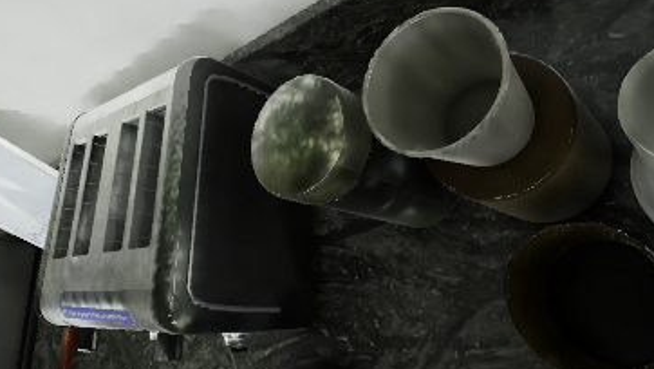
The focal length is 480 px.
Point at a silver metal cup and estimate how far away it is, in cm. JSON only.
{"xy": [488, 118], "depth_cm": 24.0}
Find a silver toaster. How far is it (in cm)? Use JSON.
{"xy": [156, 221], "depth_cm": 42.8}
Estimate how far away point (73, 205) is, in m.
0.579
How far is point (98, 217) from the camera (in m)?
0.501
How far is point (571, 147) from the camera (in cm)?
29.6
